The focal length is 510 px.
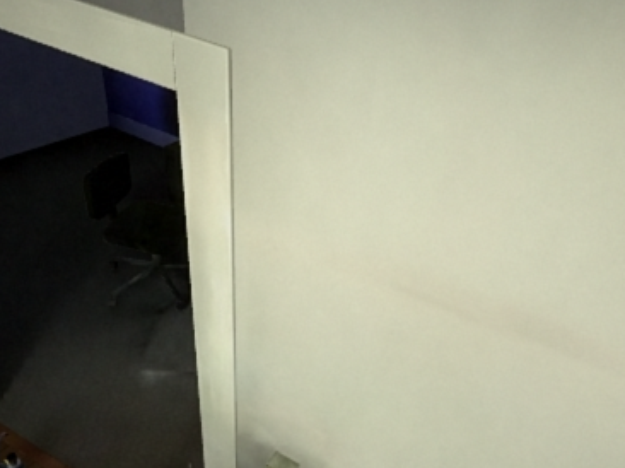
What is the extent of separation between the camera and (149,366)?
10.281ft

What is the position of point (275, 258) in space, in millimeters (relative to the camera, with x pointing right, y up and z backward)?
(-65, -50, -1051)

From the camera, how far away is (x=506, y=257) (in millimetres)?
756

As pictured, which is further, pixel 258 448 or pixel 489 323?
pixel 258 448

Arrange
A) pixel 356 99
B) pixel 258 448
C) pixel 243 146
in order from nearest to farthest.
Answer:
pixel 356 99 < pixel 243 146 < pixel 258 448

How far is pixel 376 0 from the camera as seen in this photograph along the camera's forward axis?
0.70m

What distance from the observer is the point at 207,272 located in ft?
3.86

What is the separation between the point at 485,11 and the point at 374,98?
20.8 cm

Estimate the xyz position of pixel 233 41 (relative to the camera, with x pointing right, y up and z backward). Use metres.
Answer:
(-0.122, 0.316, -0.872)

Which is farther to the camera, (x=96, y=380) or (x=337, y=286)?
(x=96, y=380)

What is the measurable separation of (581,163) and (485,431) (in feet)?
1.89

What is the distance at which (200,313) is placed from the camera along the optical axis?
1.26 meters

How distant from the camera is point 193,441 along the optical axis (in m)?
2.73

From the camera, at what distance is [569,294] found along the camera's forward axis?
721mm

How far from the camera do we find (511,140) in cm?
67.3

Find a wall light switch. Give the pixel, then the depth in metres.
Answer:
(279, 465), 1.357 metres

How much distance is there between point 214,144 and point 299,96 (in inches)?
8.68

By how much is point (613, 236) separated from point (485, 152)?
0.22m
